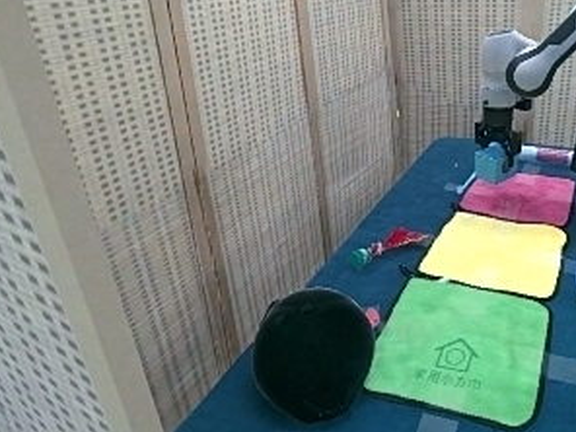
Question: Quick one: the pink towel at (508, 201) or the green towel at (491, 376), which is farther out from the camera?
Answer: the pink towel

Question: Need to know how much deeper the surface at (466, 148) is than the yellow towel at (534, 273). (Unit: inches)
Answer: approx. 24.7 inches

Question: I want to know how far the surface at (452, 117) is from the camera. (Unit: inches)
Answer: approx. 68.2 inches

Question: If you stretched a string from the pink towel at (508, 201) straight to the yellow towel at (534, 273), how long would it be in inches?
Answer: approx. 12.7 inches

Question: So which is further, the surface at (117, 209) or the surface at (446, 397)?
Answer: the surface at (117, 209)

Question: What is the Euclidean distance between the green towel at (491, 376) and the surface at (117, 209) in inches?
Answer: approx. 28.1 inches

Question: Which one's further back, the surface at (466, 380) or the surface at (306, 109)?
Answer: the surface at (306, 109)

